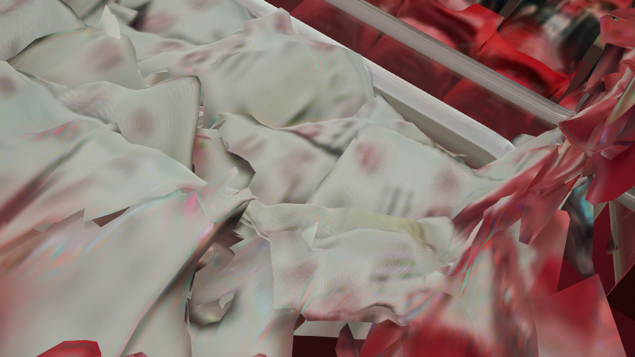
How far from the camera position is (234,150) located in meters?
0.566

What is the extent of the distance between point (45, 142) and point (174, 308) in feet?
0.216

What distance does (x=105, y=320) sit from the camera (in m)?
0.466

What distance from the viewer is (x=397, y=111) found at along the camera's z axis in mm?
602

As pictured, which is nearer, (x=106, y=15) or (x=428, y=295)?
(x=428, y=295)

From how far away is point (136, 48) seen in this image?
0.607 m

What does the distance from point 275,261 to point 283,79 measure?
0.106 meters

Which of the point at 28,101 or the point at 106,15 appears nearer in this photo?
the point at 28,101

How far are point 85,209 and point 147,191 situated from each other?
1.8cm

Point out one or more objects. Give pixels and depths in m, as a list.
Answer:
- white candy packet (382, 263): 0.514 m

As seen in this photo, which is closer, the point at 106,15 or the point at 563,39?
the point at 106,15

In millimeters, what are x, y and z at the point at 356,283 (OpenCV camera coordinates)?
(11, 29, 506)

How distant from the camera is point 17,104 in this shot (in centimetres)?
51.5

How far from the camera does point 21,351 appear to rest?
0.460 metres

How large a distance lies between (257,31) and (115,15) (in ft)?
0.171

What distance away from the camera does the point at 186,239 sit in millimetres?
481

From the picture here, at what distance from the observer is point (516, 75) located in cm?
73.9

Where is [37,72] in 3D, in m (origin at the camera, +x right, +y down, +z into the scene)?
(-0.086, -0.032, 0.555)
